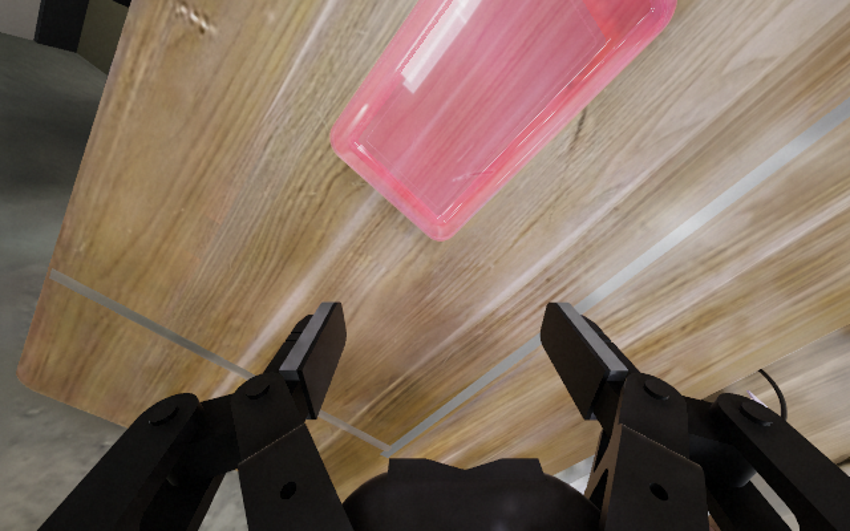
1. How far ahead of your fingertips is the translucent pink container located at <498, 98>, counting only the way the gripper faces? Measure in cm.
10.0 cm.
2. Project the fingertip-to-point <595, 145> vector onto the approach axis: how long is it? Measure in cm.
15.8 cm.
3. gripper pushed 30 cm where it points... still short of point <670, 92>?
No.
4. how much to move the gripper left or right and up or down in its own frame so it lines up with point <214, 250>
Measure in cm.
Left 22.9 cm and down 3.6 cm.
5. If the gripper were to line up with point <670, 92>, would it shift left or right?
Right.
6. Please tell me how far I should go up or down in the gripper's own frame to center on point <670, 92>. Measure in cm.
Up 10.3 cm.
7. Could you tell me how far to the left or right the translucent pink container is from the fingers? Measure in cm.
Right 3.9 cm.
